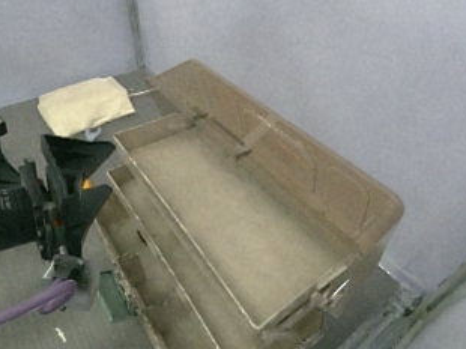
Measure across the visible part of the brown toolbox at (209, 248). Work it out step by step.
Physical size ≈ 34.9 cm
Edges: (150, 338), (293, 124)
Size in pixels = √((293 − 150)² + (338 − 124)²) = 257 px
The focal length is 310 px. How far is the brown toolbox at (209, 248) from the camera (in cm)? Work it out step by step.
Distance from the camera = focal length × physical size ÷ size in pixels = 310 × 34.9 ÷ 257 = 42.1 cm
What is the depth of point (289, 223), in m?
0.455
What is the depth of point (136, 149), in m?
0.572
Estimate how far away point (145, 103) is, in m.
1.060
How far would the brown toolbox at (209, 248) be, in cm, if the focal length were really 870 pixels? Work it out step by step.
Distance from the camera = focal length × physical size ÷ size in pixels = 870 × 34.9 ÷ 257 = 118.1 cm
